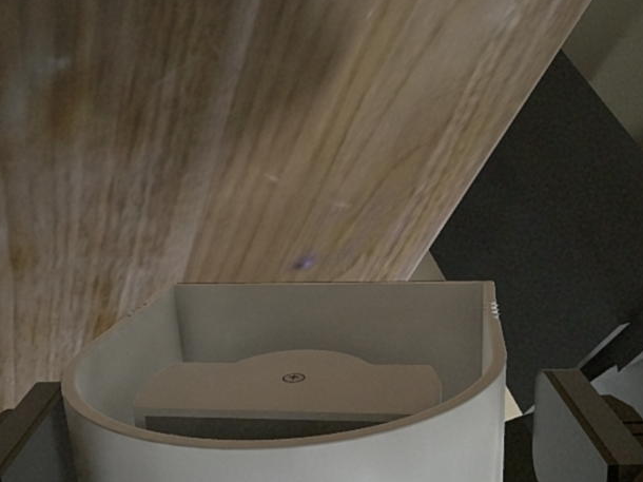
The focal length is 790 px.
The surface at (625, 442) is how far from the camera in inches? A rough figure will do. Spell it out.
five inches

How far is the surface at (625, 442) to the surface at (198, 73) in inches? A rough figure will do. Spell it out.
five inches

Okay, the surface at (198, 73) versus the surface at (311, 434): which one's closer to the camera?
the surface at (311, 434)

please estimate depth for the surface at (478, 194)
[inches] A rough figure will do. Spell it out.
twenty-six inches

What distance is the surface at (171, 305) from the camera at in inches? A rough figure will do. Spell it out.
eight inches

